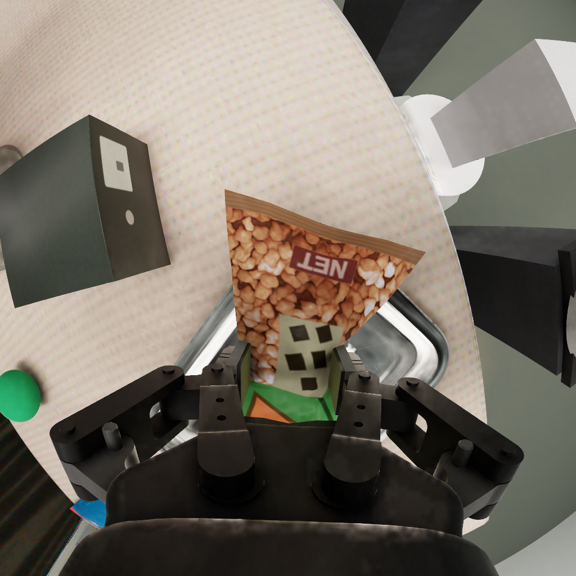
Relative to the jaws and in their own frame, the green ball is 29.7 cm left, 10.4 cm down and 3.9 cm forward.
